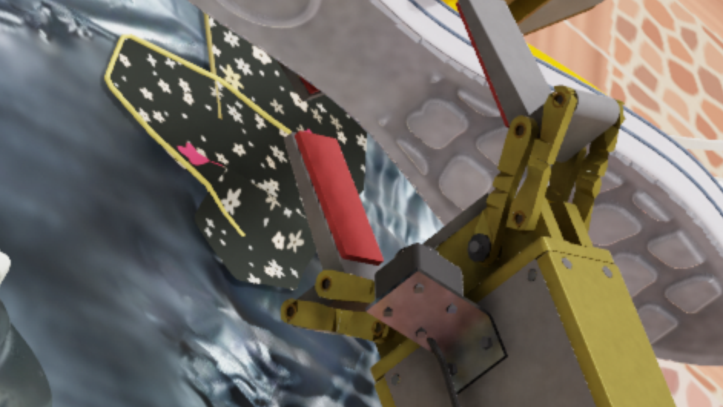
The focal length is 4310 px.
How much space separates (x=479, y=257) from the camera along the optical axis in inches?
60.71

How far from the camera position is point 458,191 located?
66.51 inches

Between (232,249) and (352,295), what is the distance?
30.8cm

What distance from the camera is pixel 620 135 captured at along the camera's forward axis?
5.471 ft

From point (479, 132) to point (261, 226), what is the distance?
0.834 feet

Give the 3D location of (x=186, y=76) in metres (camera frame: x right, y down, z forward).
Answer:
(-0.079, -0.057, 1.940)

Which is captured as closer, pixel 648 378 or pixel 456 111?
pixel 648 378

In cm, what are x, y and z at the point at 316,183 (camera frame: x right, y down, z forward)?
(-1.7, -0.7, 161.0)

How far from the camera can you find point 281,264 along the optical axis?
1906 mm

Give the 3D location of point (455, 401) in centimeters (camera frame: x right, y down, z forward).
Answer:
(3.3, 7.0, 152.6)

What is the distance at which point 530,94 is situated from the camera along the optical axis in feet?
5.102

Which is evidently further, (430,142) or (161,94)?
(161,94)

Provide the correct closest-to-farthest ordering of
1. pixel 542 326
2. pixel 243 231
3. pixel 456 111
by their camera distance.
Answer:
pixel 542 326 → pixel 456 111 → pixel 243 231

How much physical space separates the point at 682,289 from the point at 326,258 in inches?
6.74

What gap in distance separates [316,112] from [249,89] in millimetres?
44

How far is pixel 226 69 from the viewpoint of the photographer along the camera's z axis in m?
1.972

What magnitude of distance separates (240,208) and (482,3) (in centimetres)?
34.6

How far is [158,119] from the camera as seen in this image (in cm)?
190.5

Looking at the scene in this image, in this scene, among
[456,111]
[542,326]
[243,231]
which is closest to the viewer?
[542,326]

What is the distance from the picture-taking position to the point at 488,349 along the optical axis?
1.527m

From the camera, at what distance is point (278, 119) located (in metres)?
1.978

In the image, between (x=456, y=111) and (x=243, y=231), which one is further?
(x=243, y=231)

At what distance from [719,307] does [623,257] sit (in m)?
0.046
